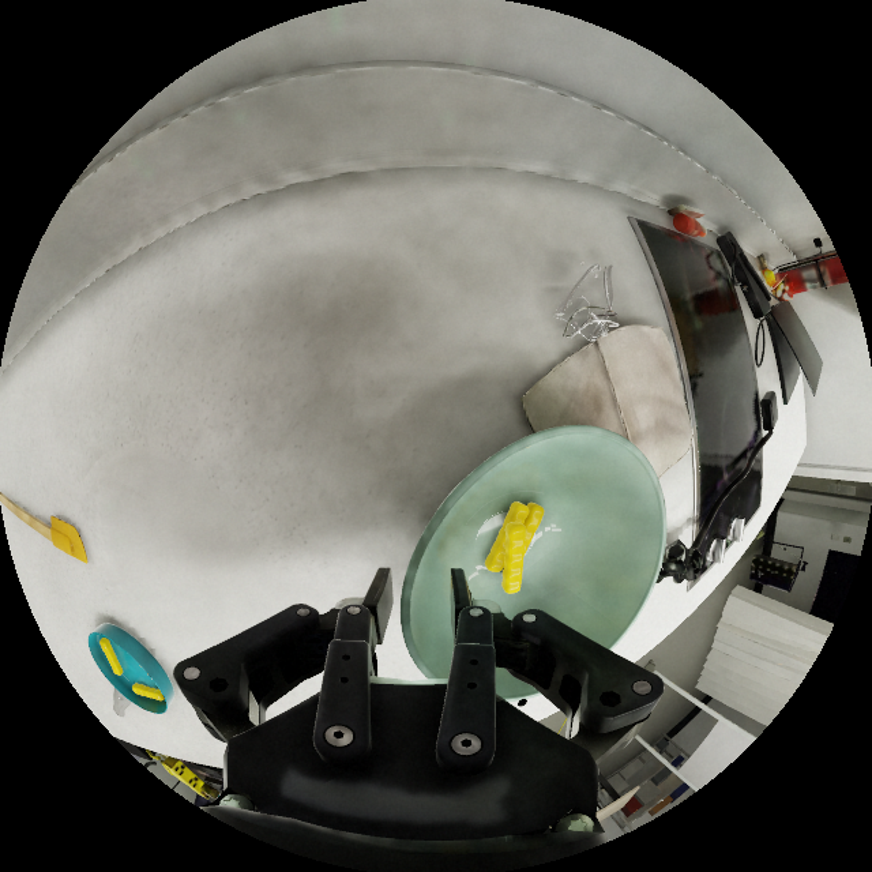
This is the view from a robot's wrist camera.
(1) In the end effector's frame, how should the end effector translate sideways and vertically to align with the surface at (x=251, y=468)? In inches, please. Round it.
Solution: left by 5in and up by 2in
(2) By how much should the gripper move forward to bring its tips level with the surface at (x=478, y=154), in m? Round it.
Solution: approx. 0.07m
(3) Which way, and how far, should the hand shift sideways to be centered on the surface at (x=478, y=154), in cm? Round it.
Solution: right by 5cm
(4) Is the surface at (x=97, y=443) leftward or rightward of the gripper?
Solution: left
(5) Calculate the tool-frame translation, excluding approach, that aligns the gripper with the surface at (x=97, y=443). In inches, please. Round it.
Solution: left by 11in and up by 3in
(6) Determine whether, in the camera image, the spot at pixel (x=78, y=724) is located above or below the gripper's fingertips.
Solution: below
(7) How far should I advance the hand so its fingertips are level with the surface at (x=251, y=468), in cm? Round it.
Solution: approx. 4cm
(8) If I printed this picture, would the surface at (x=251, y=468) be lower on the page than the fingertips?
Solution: no
